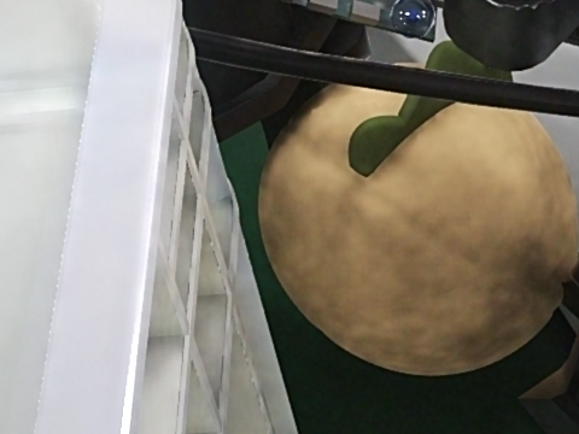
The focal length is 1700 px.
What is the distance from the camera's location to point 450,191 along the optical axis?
15.98 inches

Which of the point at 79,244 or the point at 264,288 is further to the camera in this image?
the point at 264,288

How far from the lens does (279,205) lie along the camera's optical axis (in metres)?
0.424

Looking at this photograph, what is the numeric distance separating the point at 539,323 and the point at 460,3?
0.430 feet

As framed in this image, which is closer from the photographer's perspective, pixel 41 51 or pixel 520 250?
pixel 41 51

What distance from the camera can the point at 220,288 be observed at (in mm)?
284

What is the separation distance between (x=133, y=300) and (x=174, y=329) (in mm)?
28

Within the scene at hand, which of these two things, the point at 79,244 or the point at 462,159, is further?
the point at 462,159

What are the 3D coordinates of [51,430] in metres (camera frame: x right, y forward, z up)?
(-0.029, 0.209, -0.026)

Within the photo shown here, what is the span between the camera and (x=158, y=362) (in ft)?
0.806

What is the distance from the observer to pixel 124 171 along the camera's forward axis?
23.7 centimetres

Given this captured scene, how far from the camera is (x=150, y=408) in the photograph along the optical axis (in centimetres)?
24.0

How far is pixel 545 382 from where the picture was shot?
357 millimetres

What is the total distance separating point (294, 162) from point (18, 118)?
14.6 cm

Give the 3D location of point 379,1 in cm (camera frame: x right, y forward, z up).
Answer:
(2.3, 42.8, 5.4)

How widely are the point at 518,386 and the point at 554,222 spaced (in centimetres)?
7.5

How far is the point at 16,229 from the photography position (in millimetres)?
302
